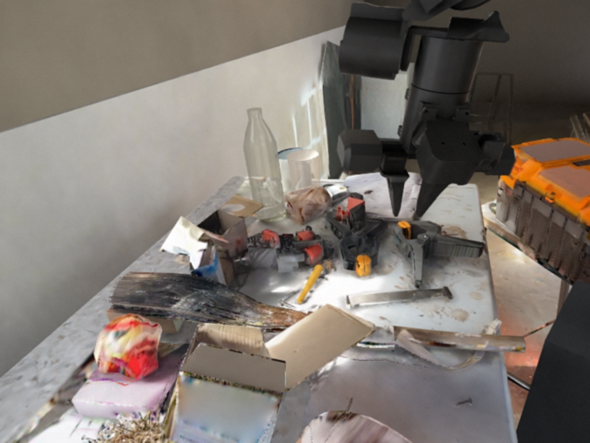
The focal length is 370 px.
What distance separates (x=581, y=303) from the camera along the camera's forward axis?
47.5 centimetres

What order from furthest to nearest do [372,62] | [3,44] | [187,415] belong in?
[3,44]
[372,62]
[187,415]

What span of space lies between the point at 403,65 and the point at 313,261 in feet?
1.103

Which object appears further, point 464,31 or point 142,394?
point 142,394

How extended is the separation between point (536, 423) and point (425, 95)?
1.507 feet

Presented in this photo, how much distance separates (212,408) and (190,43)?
3.430 ft

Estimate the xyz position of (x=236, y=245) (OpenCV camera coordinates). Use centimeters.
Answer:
(-10.5, 4.3, 65.5)

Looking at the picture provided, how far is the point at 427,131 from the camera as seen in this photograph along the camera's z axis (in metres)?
0.349

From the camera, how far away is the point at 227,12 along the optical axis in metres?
1.227

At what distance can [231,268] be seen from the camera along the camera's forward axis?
1.939 feet

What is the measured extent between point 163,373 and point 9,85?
1.818 feet

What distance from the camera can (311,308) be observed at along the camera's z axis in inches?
19.67

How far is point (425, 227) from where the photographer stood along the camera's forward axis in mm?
611

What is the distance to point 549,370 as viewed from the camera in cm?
44.5

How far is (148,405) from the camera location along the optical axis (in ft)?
1.250

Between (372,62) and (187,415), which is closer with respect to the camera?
(187,415)

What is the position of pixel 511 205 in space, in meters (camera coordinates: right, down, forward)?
(0.539, -0.039, 0.912)
